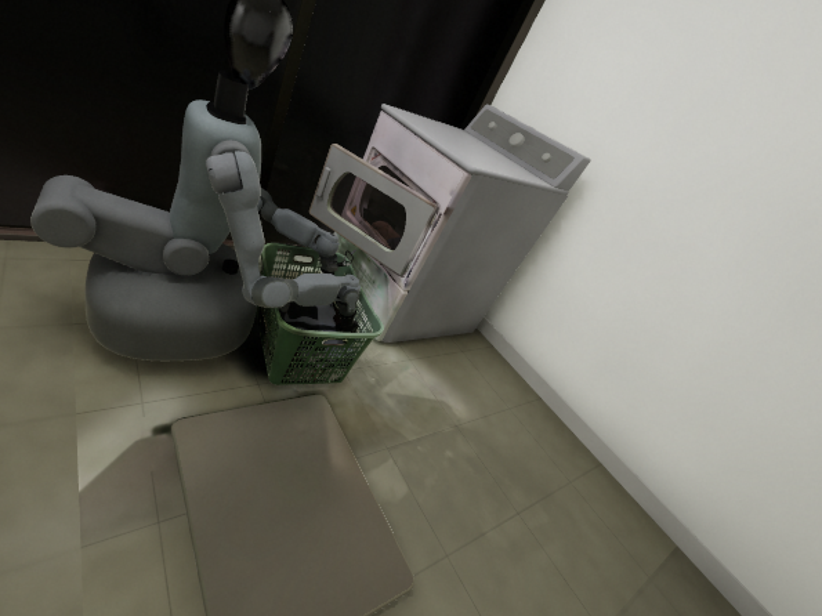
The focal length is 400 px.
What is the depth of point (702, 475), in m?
1.602
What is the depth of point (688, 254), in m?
1.622
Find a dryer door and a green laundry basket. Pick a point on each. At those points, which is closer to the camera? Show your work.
Dryer door: at (359, 210), depth ~ 181.9 cm
Green laundry basket: at (283, 343), depth ~ 139.2 cm
Comparison: 139.2 < 181.9
Answer: green laundry basket
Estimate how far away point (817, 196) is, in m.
1.341
